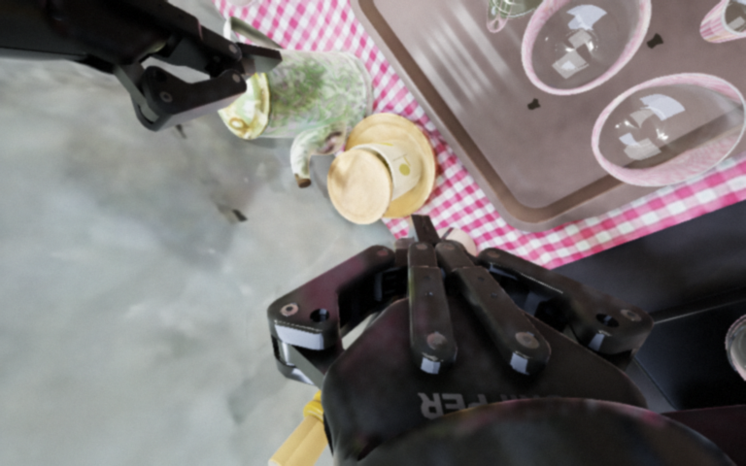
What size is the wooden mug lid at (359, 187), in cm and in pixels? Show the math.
Actual size ≈ 9.8 cm
Edges: (359, 149), (359, 224)
Apparent size = 224 - 149 = 75 px
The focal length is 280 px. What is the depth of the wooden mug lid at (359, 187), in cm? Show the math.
Distance = focal length * actual size / apparent size = 280 * 9.8 / 75 = 36.6 cm
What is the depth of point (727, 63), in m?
0.243
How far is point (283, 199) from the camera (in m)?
0.378
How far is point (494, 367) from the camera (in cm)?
7.5
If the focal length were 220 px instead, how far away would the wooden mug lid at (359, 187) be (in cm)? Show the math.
Distance = focal length * actual size / apparent size = 220 * 9.8 / 75 = 28.7 cm
